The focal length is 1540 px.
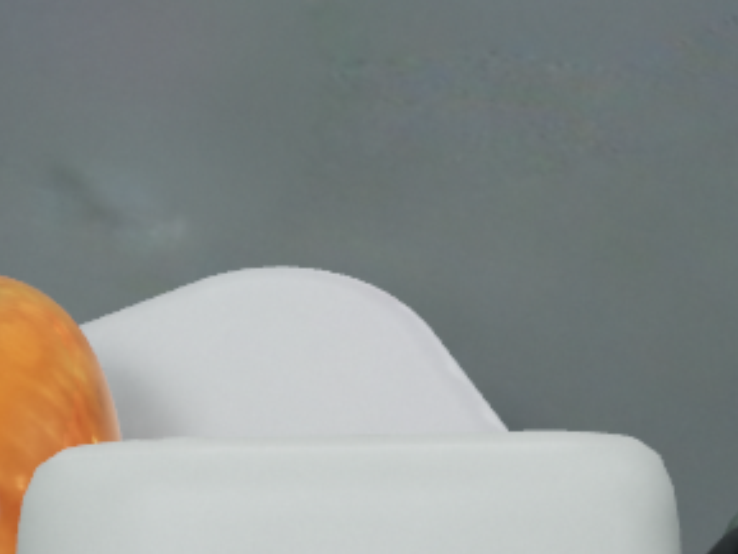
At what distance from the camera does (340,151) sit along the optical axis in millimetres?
480

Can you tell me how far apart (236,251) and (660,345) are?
12.4 cm

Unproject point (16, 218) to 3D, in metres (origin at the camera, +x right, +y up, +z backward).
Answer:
(-0.105, 0.018, -0.463)

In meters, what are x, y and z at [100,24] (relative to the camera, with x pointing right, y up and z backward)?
(-0.091, 0.086, -0.531)

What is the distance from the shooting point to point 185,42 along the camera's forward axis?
522 millimetres

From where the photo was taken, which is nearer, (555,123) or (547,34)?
(555,123)

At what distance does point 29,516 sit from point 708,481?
0.295m

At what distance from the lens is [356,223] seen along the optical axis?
1.497 feet

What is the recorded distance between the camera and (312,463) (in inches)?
4.32

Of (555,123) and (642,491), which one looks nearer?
(642,491)

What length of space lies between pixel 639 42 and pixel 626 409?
0.160 meters

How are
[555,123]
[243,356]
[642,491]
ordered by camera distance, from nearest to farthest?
[642,491] < [243,356] < [555,123]

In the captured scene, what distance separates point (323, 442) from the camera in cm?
11.1

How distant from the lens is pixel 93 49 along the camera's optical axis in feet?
1.709

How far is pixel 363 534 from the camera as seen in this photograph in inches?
4.23

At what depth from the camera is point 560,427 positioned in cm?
39.9

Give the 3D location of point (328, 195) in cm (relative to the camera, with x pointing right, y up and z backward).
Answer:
(-1.2, 2.4, -46.6)

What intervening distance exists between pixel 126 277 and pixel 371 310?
155 millimetres

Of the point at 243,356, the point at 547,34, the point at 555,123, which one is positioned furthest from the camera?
the point at 547,34

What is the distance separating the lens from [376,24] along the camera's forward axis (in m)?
0.526

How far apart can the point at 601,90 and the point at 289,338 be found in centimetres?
22.6

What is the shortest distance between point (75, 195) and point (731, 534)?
0.363 meters
